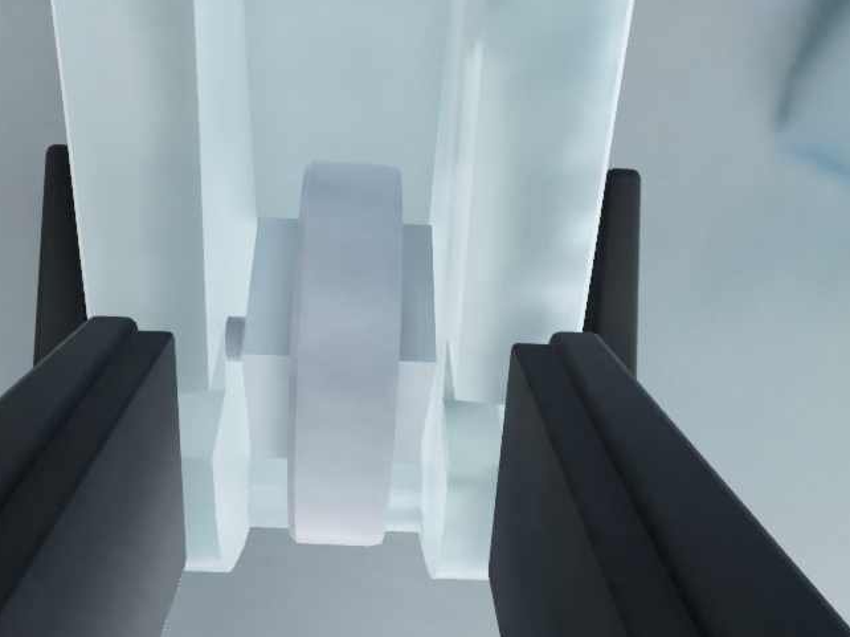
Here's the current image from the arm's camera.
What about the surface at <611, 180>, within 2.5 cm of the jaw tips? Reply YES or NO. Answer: NO.
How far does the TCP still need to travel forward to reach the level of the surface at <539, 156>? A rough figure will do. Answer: 1 cm.
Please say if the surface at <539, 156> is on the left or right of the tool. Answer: Right.
